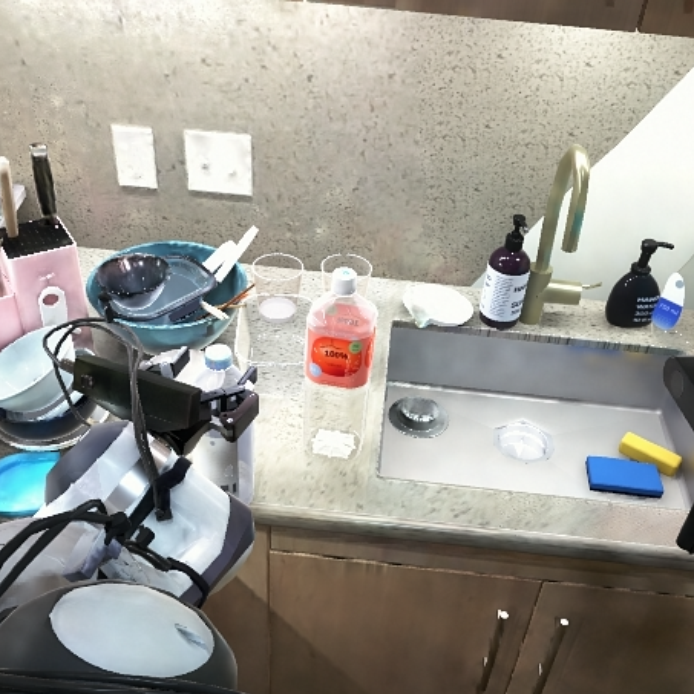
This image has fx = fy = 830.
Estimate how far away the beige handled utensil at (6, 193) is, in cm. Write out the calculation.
Real size ≈ 12.0 cm
Opposite edges: (1, 158), (14, 240)
Apparent size = √((14 − 1)² + (240 − 158)²) = 83 px
Depth = focal length × real size / apparent size = 830 × 12.0 / 83 = 120.0 cm
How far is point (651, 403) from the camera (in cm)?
160.2
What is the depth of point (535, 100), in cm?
139.9
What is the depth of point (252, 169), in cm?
151.1
